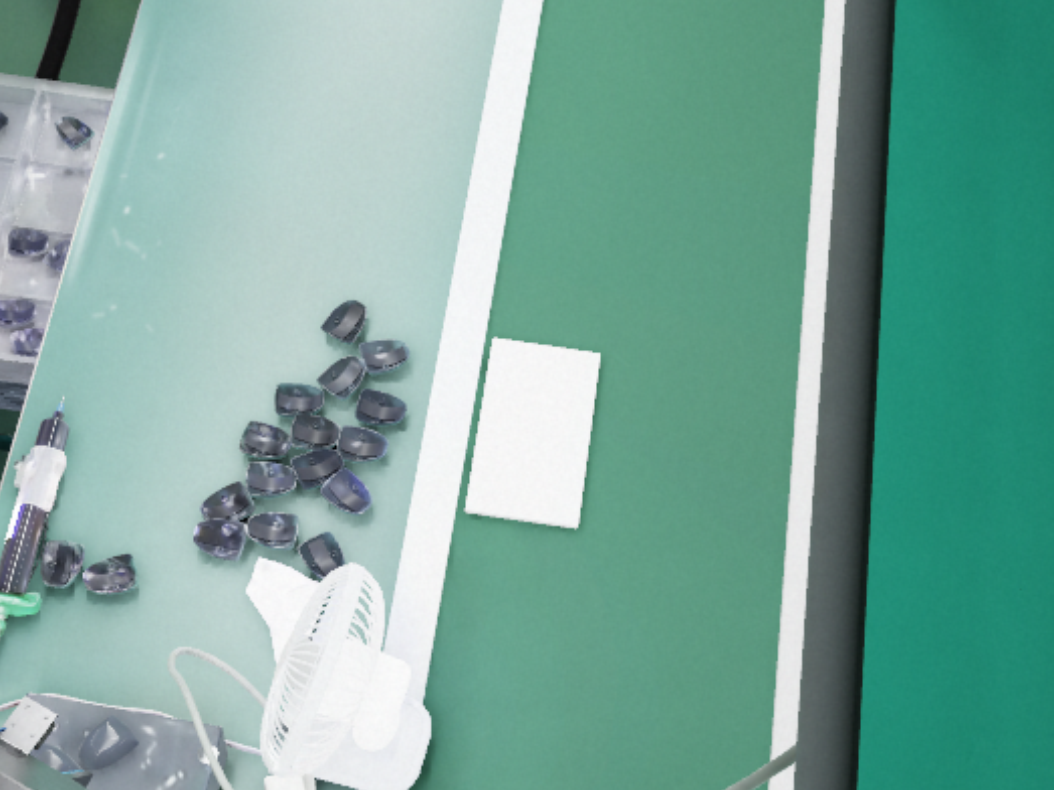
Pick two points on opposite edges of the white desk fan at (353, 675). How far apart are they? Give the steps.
True size ≈ 10.3 cm
Edge pixels: (276, 663), (409, 685)
Size in pixels = sqrt((409 - 276)^2 + (685 - 663)^2) = 135 px
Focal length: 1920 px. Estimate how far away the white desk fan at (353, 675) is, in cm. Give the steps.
Distance = focal length * true size / size in pixels = 1920 * 10.3 / 135 = 146.5 cm
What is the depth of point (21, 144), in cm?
218.6
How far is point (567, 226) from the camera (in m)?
1.88
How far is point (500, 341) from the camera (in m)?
1.80
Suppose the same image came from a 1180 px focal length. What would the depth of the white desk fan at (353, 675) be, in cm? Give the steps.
Distance = focal length * true size / size in pixels = 1180 * 10.3 / 135 = 90.0 cm
